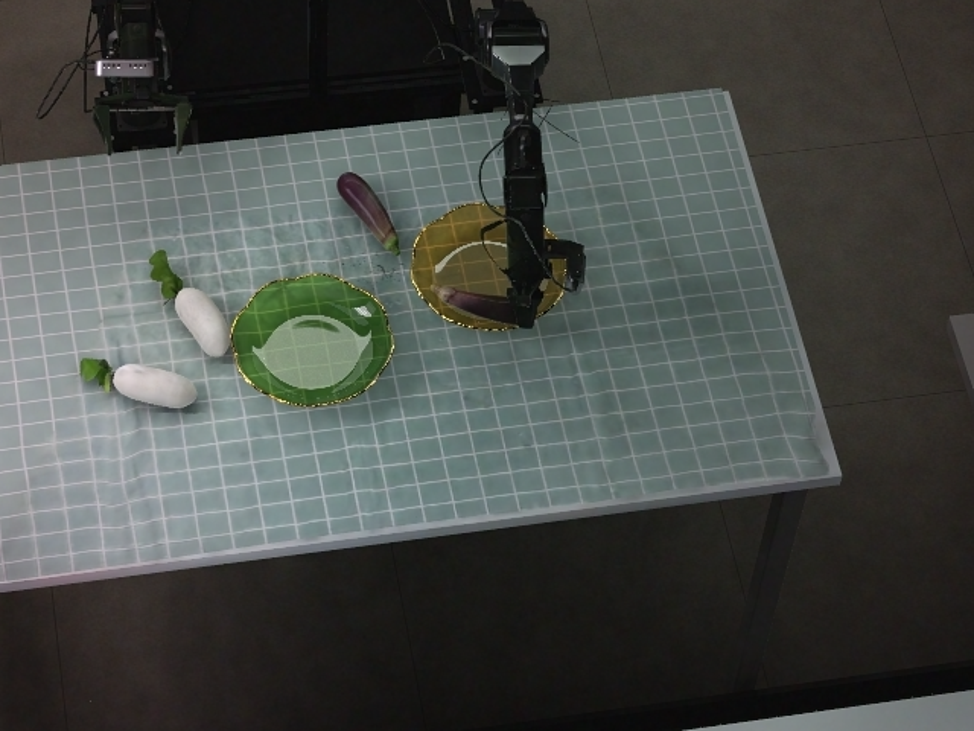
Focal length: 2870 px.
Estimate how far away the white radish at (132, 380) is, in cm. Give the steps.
Actual span ≈ 18.7 cm
Opposite edges: (80, 367), (196, 396)
Span in the image = √((196 − 80)² + (396 − 367)²) = 120 px
Depth = focal length × actual span / span in the image = 2870 × 18.7 / 120 = 447.2 cm
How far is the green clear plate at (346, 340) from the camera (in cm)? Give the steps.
Actual span ≈ 24.1 cm
Opposite edges: (234, 353), (389, 328)
Span in the image = √((389 − 234)² + (353 − 328)²) = 157 px
Depth = focal length × actual span / span in the image = 2870 × 24.1 / 157 = 440.6 cm
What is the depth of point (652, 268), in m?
4.527
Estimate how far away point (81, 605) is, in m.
4.985
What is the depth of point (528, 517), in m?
4.257
